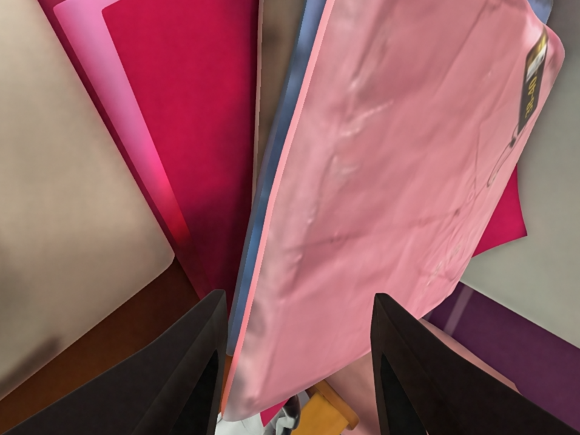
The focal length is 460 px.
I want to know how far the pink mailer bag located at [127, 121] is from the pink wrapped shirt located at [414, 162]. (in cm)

approx 15.3 cm

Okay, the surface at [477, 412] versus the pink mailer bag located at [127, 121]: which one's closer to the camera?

The surface at [477, 412], by the look of it.

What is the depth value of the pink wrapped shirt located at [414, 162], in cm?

That's 25.7 cm.

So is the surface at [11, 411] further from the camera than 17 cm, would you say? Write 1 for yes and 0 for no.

1

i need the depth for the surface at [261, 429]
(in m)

Somewhere near 0.659 m.

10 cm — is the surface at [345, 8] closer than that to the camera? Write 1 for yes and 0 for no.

0

